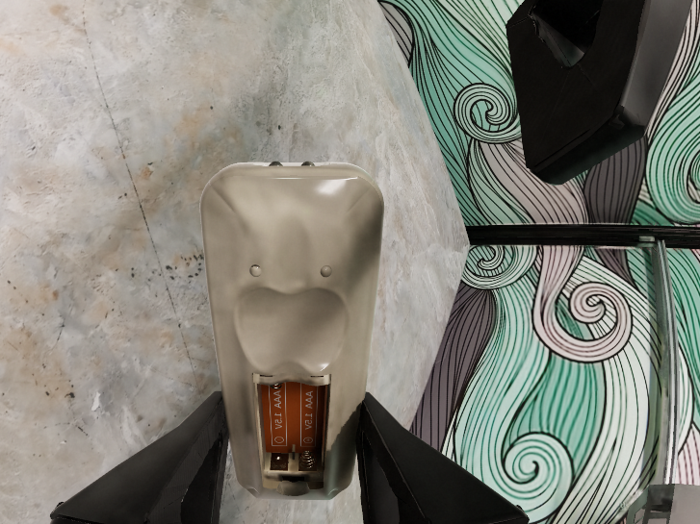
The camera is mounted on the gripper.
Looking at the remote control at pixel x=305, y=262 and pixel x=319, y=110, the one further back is pixel x=319, y=110.
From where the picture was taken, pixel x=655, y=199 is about 0.572 meters away.
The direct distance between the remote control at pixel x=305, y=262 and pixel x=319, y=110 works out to 0.308 meters.
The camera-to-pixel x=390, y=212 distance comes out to 0.485 meters.
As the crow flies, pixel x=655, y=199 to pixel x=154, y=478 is 0.791 meters.
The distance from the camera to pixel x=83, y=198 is 0.186 meters.
